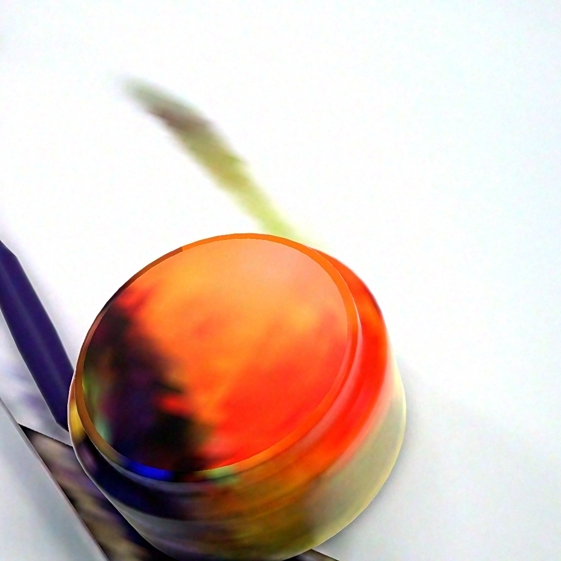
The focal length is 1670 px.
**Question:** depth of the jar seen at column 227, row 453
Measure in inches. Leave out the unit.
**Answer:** 17.3

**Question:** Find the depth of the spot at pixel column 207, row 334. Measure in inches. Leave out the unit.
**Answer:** 17.8

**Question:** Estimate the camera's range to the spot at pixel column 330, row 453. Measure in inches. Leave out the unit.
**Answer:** 17.8

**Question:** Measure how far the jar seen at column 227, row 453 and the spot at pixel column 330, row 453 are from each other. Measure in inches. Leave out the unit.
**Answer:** 1.2

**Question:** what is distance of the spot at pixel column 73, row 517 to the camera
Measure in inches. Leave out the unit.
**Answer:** 19.8

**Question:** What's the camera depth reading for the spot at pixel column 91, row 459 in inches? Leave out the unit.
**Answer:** 18.0

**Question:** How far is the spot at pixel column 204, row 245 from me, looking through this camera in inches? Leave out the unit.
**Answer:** 18.2

